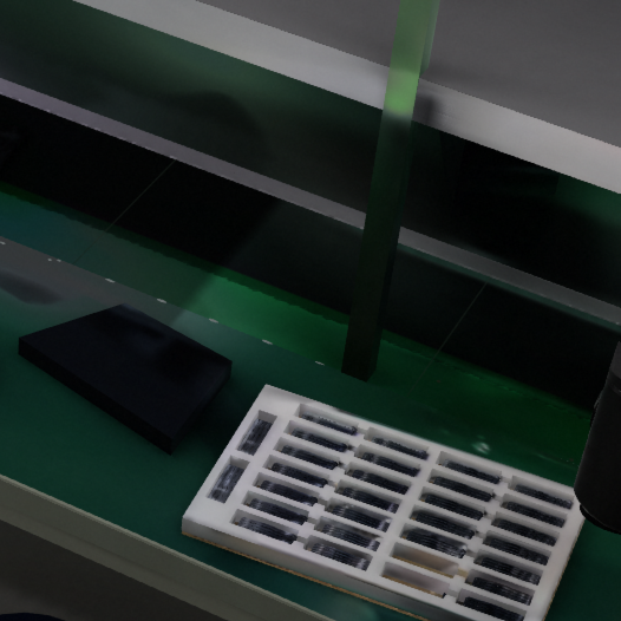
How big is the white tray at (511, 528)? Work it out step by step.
True size ~ 42.5 cm
Edge pixels: (220, 454), (561, 577)
Apparent size = sqrt((561 - 220)**2 + (577 - 454)**2) = 363 px
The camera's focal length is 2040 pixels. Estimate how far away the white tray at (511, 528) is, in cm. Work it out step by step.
Depth = focal length * true size / apparent size = 2040 * 42.5 / 363 = 238.8 cm
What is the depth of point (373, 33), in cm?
234.3
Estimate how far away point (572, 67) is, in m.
2.325
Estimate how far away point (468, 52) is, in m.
2.330
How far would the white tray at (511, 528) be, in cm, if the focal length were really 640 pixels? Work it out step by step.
Depth = focal length * true size / apparent size = 640 * 42.5 / 363 = 74.9 cm
